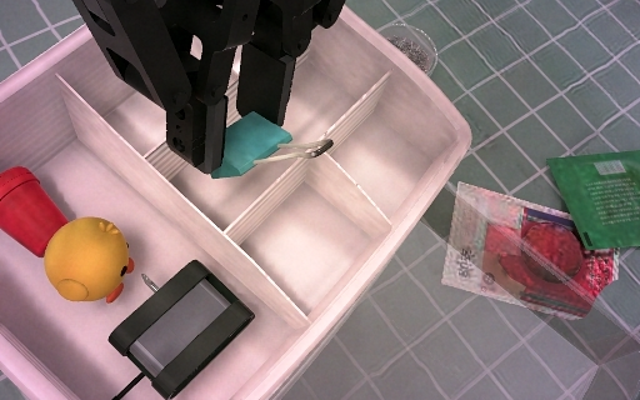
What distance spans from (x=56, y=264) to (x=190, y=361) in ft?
0.209

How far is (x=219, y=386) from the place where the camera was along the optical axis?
11.05 inches

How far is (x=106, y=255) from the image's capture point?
264 millimetres

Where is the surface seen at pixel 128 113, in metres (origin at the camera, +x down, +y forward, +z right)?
(-0.042, 0.327, -0.093)

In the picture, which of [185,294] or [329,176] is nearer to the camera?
[185,294]

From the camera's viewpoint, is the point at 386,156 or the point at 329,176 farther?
the point at 386,156

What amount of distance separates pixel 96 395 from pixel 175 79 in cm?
13.7

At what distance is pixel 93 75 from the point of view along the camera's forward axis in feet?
0.970

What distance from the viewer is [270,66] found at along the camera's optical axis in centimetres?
27.1

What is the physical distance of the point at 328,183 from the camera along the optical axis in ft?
1.027

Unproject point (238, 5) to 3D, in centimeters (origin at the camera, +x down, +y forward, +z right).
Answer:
(-6.0, 21.0, -2.5)

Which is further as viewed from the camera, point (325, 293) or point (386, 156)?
point (386, 156)

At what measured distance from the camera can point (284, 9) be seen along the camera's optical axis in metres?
0.249

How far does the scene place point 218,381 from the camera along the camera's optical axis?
282mm

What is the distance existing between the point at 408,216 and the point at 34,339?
165mm

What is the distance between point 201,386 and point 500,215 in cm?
34.7

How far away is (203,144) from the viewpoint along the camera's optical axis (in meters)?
0.258
